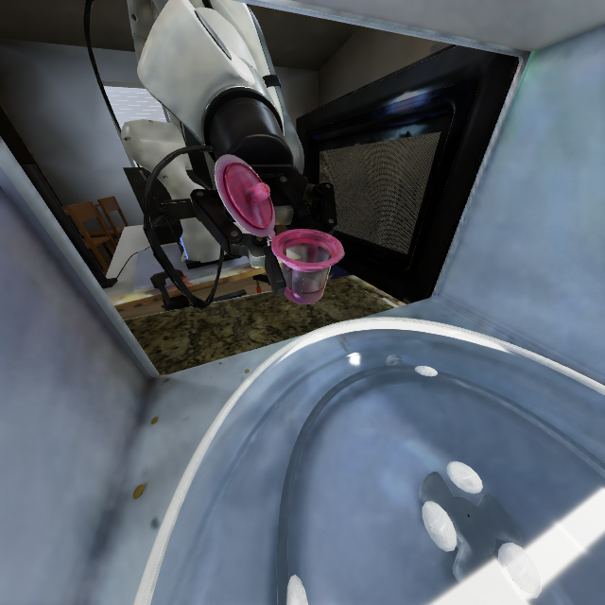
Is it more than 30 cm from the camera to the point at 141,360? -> No
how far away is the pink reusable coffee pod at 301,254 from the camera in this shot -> The pink reusable coffee pod at 301,254 sits about 17.0 cm away.
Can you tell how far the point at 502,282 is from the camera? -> Maybe 18.6 cm.
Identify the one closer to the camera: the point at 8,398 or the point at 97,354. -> Pretty sure it's the point at 8,398.
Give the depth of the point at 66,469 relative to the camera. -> The depth is 8.6 cm.
